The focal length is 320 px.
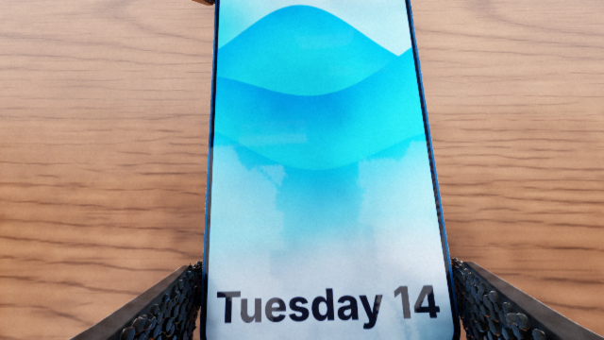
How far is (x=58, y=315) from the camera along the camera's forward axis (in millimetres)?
152

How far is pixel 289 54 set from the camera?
0.117m

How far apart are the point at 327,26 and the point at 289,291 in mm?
94

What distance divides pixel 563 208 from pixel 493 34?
13.5 centimetres

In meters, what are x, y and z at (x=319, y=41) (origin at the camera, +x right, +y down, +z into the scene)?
(0.006, -0.048, 0.118)

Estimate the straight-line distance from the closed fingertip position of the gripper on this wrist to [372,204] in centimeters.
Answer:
2.7

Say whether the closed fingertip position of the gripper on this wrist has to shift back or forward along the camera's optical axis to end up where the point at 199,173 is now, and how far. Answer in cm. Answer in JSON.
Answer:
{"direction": "forward", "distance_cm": 8.8}

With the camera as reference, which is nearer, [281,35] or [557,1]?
[281,35]

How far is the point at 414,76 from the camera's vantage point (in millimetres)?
111

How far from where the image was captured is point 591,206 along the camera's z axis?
0.557ft

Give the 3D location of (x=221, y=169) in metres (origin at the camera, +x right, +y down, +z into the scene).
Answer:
(-0.027, 0.000, 0.107)

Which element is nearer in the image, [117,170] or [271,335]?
[271,335]

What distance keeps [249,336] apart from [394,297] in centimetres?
4.3

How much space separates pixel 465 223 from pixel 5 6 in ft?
1.259

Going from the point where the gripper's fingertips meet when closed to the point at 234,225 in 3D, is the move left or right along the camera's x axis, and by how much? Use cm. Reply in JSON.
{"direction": "left", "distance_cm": 2.9}

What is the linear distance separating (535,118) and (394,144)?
5.84 inches

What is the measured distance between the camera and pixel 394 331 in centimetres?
9.0

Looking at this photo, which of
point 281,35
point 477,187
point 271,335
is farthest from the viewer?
point 477,187

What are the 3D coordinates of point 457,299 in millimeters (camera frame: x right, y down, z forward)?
(47, 39, 96)

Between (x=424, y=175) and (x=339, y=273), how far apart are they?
41 mm

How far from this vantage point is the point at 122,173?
18.7 centimetres

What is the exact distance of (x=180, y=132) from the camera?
200mm

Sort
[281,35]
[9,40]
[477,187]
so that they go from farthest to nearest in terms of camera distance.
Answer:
[9,40] → [477,187] → [281,35]

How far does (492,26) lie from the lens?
23.6cm

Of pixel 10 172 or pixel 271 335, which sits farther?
pixel 10 172

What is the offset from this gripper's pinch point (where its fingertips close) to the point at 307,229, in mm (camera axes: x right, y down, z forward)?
(-5, -15, 1)

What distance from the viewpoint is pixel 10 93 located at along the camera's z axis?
0.219m
